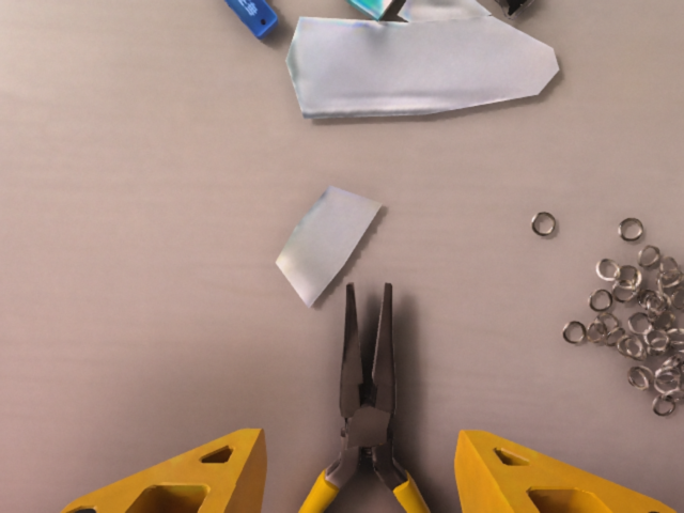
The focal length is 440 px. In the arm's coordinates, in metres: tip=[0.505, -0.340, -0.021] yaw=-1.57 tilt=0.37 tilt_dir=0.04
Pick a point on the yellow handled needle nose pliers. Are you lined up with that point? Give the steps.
Yellow handled needle nose pliers: at (374, 410)
Going straight down, the gripper lands at: (356, 379)
Offset right in the image ≈ 0.005 m
Offset up in the image ≈ -0.010 m
Image right, in the arm's axes = (cos(yaw), sin(yaw)) = (cos(-1.57), sin(-1.57)) = (0.001, -1.000)
Image up, in the arm's axes = (-sin(yaw), cos(yaw)) = (1.000, 0.001)
Move = offset right * image right + offset up * image up = 0.005 * (0.001, -1.000) + (-0.010) * (1.000, 0.001) = (-0.010, -0.005) m
Goal = tip + move = (0.505, -0.340) + (-0.010, -0.005) = (0.495, -0.345) m
Distance to move = sqrt((-0.010)^2 + (-0.005)^2) = 0.011 m
Lined up (within 0.02 m)? 0.011 < 0.02, so yes
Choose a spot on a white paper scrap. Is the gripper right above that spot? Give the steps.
White paper scrap: at (309, 274)
Going straight down, the gripper lands at: (356, 379)
Offset right in the image ≈ -0.015 m
Offset up in the image ≈ 0.032 m
Image right, in the arm's axes = (cos(yaw), sin(yaw)) = (cos(-1.57), sin(-1.57)) = (0.001, -1.000)
Image up, in the arm's axes = (-sin(yaw), cos(yaw)) = (1.000, 0.001)
Move = offset right * image right + offset up * image up = -0.015 * (0.001, -1.000) + 0.032 * (1.000, 0.001) = (0.032, 0.015) m
Goal = tip + move = (0.505, -0.340) + (0.032, 0.015) = (0.537, -0.325) m
Distance to move = sqrt(0.032^2 + 0.015^2) = 0.035 m
Lined up (within 0.02 m)? 0.035 >= 0.02, so no
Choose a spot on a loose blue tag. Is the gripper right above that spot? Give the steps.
Loose blue tag: at (259, 9)
Going straight down, the gripper lands at: (356, 379)
Offset right in the image ≈ -0.029 m
Offset up in the image ≈ 0.111 m
Image right, in the arm's axes = (cos(yaw), sin(yaw)) = (cos(-1.57), sin(-1.57)) = (0.001, -1.000)
Image up, in the arm's axes = (-sin(yaw), cos(yaw)) = (1.000, 0.001)
Move = offset right * image right + offset up * image up = -0.029 * (0.001, -1.000) + 0.111 * (1.000, 0.001) = (0.111, 0.029) m
Goal = tip + move = (0.505, -0.340) + (0.111, 0.029) = (0.616, -0.311) m
Distance to move = sqrt(0.111^2 + 0.029^2) = 0.115 m
Lined up (within 0.02 m)? 0.115 >= 0.02, so no
